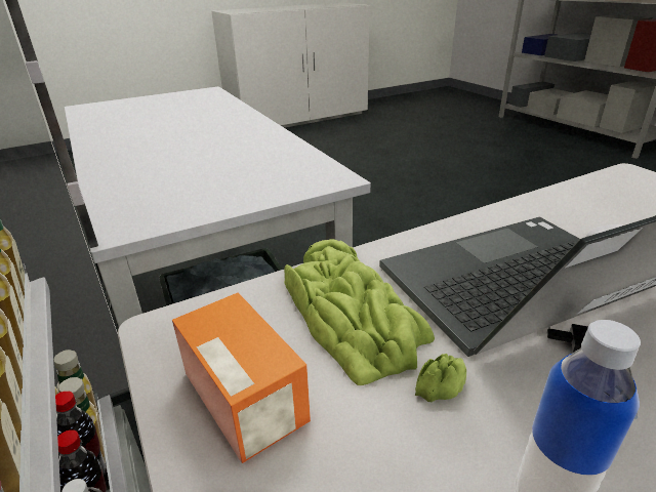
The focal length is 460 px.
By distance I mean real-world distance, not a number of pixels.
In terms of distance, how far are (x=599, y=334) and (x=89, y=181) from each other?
1.12 metres

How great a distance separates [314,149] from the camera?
127.3cm

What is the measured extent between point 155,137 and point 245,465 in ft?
3.80

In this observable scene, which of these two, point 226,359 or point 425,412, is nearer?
point 226,359

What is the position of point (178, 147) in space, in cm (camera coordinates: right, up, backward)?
(-42.5, 28.2, -131.3)

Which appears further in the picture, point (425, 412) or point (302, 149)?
point (302, 149)

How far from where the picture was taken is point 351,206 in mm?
1077

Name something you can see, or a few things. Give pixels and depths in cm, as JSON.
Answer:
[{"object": "clear water bottle", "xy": [578, 393], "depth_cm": 33.0}, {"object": "white furniture", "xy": [254, 182], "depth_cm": 108.2}, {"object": "black laptop", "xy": [535, 282], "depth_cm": 69.7}, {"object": "green cloth", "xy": [354, 314], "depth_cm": 61.4}]

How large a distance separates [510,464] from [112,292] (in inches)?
29.51

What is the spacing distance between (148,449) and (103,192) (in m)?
0.74

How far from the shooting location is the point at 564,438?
348mm

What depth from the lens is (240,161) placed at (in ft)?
3.95

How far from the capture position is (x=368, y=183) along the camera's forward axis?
1064 millimetres

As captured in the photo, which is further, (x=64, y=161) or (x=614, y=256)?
(x=64, y=161)

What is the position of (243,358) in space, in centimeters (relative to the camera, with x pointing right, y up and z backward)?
(-8.7, -11.6, -47.5)

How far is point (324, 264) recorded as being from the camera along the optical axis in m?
0.71

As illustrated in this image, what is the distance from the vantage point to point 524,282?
0.70 m

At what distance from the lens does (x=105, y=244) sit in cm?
85.4
